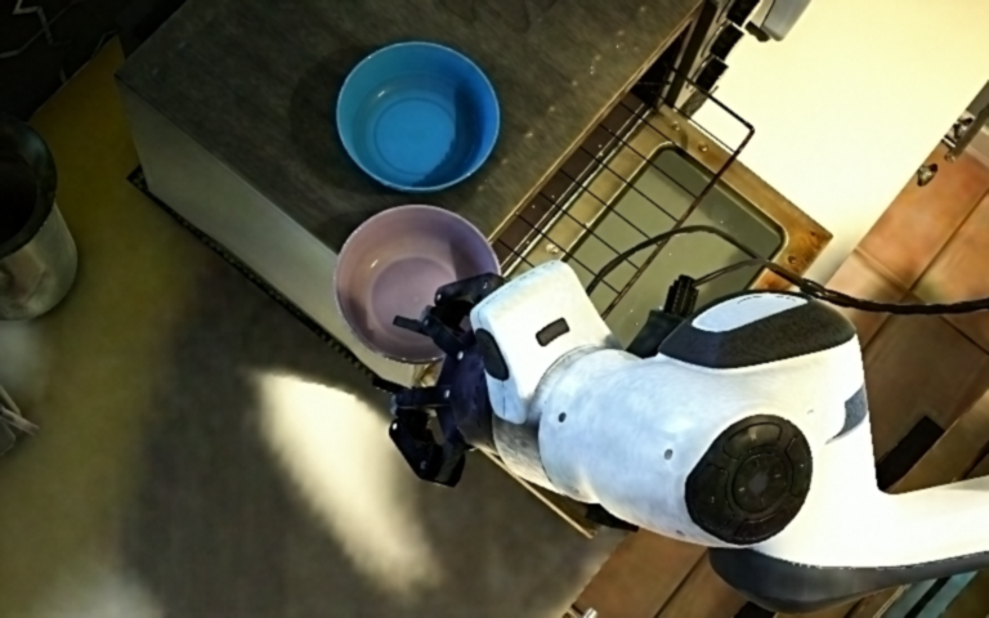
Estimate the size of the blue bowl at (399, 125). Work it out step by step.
Real span ≈ 11.5 cm
Edges: (362, 60), (473, 172)
Span in the image = √((473 - 362)² + (172 - 60)²) = 158 px
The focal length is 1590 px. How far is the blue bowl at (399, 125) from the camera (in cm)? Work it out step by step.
Distance = focal length · real span / span in the image = 1590 · 11.5 / 158 = 115.7 cm
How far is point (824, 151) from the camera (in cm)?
149.1
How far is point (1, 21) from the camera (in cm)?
127.8
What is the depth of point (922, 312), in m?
1.066
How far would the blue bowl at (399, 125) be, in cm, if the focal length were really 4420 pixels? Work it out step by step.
Distance = focal length · real span / span in the image = 4420 · 11.5 / 158 = 321.7 cm
